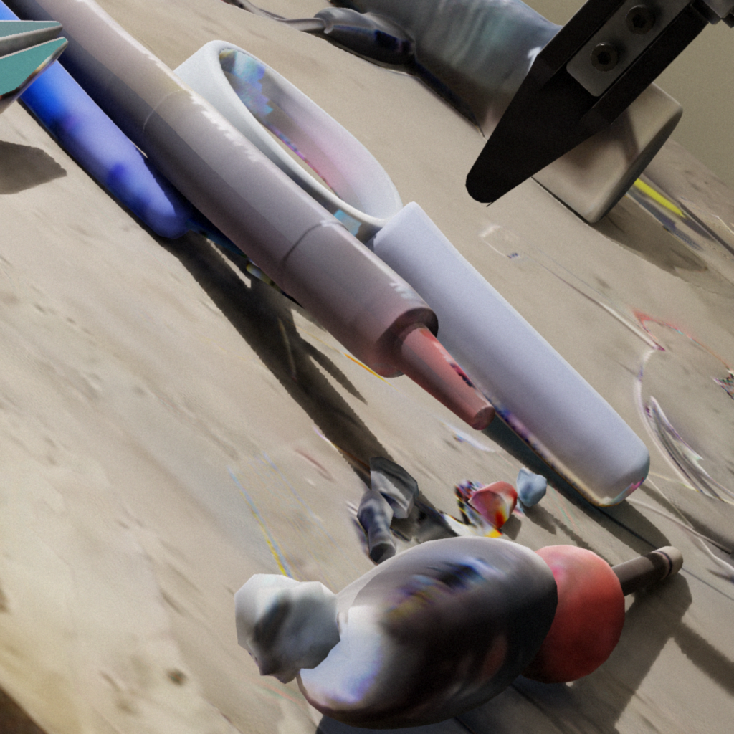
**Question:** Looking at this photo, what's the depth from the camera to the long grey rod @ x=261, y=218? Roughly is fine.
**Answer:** 17 inches

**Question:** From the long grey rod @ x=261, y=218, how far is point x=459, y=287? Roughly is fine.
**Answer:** 3 inches

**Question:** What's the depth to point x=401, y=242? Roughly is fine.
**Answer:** 19 inches

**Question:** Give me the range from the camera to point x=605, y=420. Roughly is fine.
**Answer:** 20 inches

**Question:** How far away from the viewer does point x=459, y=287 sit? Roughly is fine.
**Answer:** 19 inches

